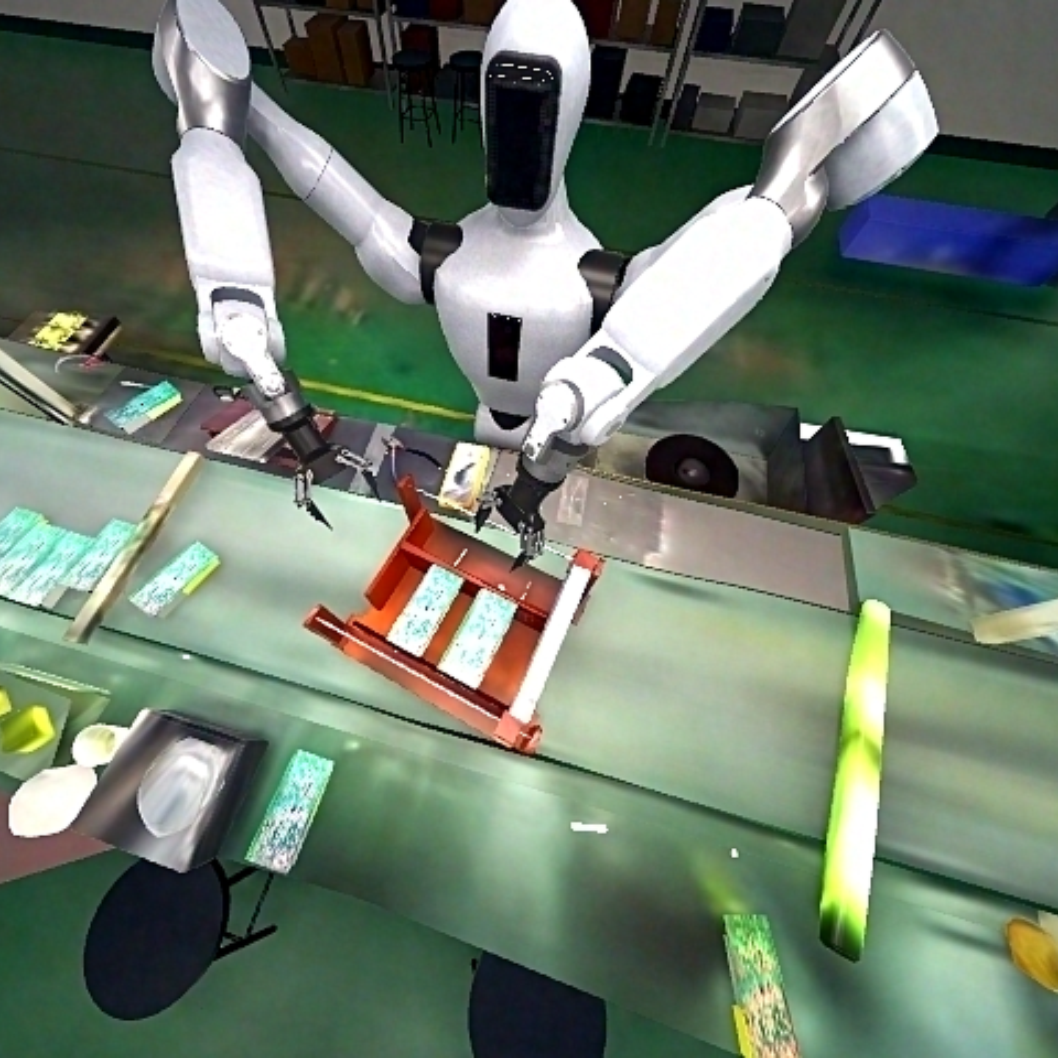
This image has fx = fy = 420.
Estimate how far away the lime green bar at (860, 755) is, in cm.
70.2
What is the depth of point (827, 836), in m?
0.70
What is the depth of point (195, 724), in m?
0.71
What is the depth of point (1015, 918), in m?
0.66
